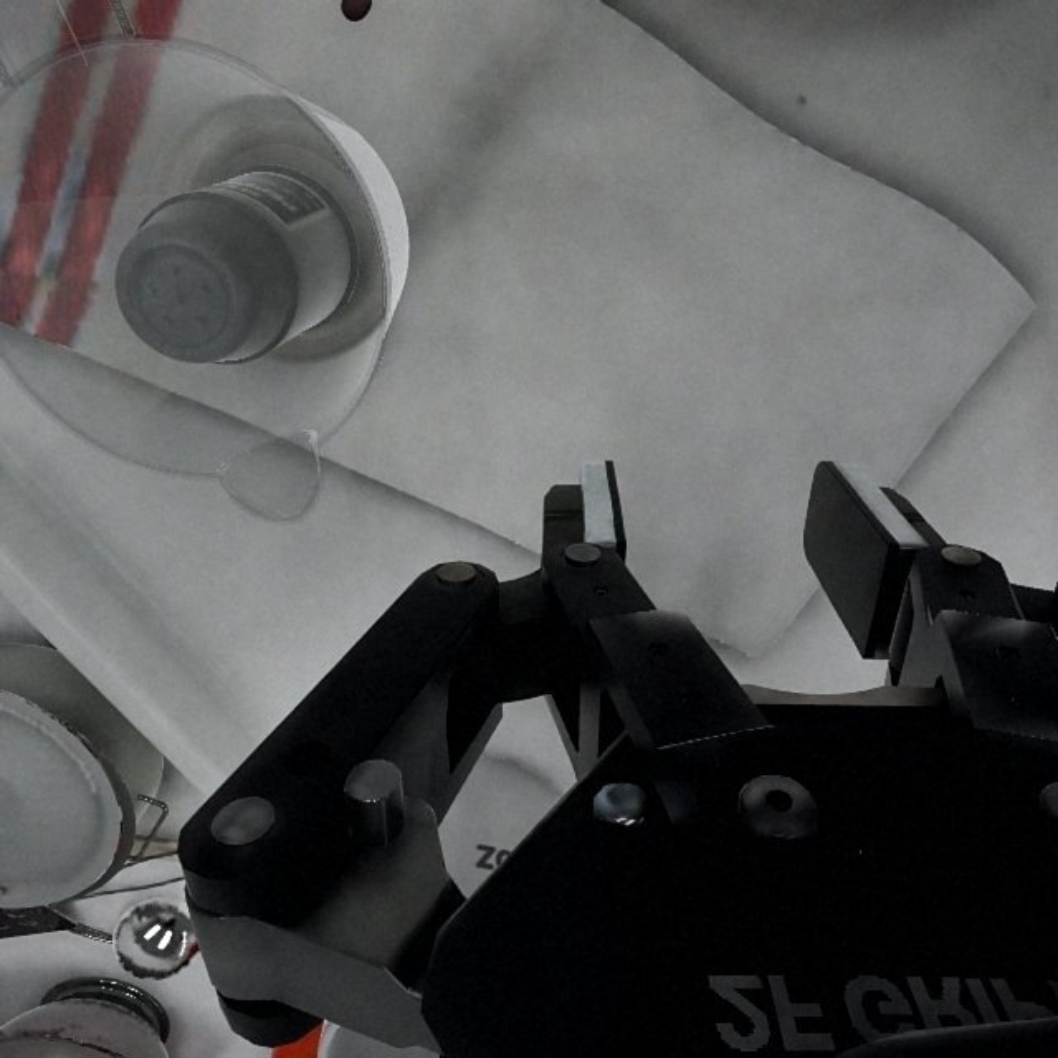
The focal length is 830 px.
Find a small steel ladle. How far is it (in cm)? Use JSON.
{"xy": [152, 938], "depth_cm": 34.7}
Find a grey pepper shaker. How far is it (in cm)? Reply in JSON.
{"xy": [250, 230], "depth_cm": 17.4}
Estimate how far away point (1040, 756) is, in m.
0.075
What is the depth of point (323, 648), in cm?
29.8
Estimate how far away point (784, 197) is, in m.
0.226
